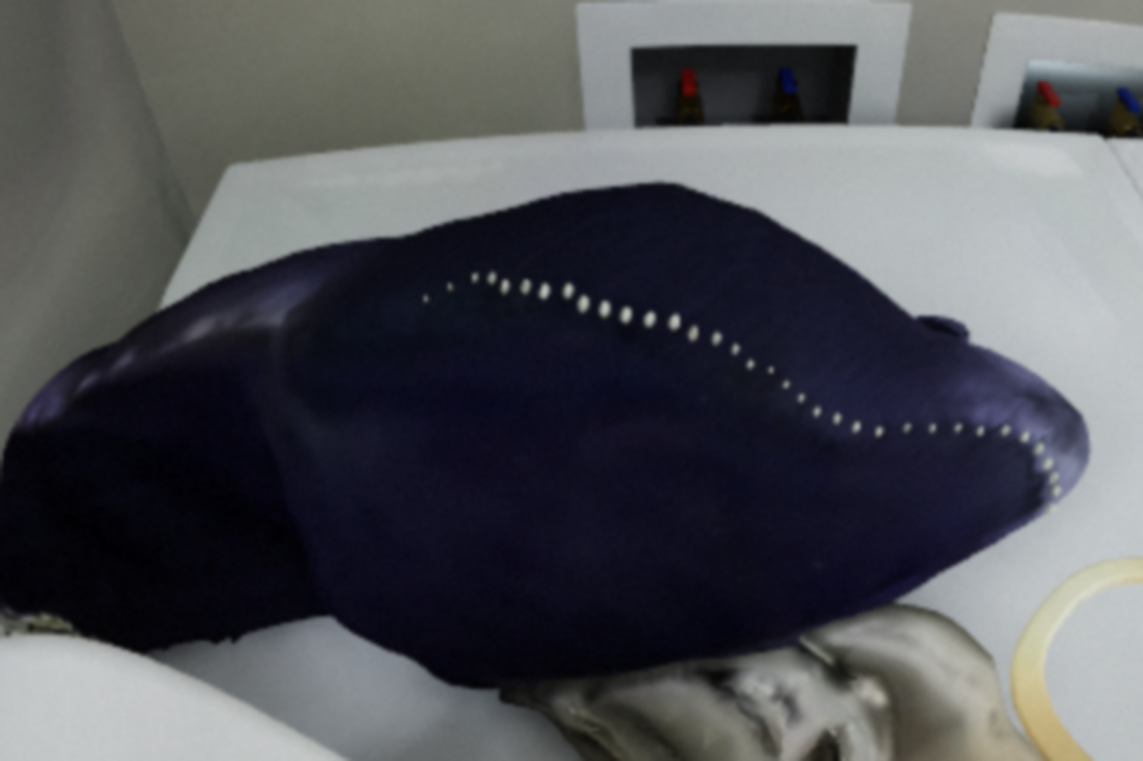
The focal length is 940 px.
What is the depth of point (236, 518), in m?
0.38
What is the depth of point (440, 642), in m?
0.35
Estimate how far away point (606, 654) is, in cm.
35.4
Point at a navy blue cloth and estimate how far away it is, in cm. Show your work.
Position in the image: (239, 437)
Opposite edges: (489, 213), (561, 679)
Size in the image = sqrt((561 - 489)**2 + (679 - 213)**2) = 472 px
Physical size ~ 18.3 cm
Distance = focal length * physical size / size in the image = 940 * 18.3 / 472 = 36.4 cm
